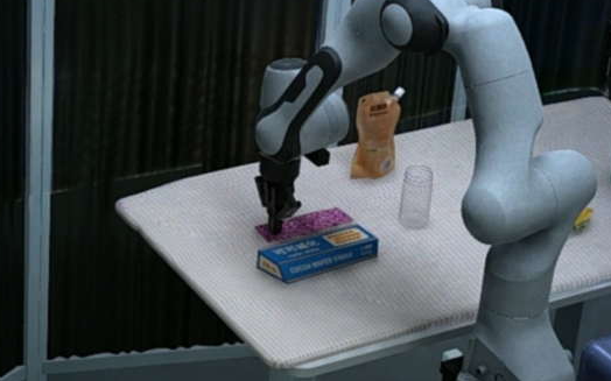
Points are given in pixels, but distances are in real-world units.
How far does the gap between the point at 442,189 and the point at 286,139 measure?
58.8cm

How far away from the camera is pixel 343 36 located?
2926 mm

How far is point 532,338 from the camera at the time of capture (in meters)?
2.850

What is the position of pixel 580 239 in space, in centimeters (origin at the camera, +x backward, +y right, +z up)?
(-338.4, 52.2, -9.3)

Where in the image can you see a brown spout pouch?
(377, 147)

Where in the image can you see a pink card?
(317, 218)

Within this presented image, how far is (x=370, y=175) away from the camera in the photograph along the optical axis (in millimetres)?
3522

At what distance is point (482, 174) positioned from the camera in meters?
2.731

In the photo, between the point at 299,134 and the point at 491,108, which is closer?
the point at 491,108

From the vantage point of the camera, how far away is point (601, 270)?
10.786 ft

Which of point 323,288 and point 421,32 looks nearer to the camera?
point 421,32

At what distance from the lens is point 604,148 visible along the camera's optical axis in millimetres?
3727

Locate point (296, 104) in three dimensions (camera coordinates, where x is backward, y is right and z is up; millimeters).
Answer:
(-2988, -15, 145)

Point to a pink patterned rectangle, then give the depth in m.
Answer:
[290,230], 3.323 m

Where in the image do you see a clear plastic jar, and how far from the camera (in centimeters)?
(419,209), 335.2 centimeters

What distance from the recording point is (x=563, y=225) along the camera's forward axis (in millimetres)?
2799

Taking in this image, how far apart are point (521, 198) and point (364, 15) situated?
0.415 metres

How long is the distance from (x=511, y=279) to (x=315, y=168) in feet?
2.716

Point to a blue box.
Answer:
(325, 255)

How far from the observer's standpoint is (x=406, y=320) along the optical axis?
3.089 meters

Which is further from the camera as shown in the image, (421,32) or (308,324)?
(308,324)

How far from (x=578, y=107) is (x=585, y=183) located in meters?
1.117
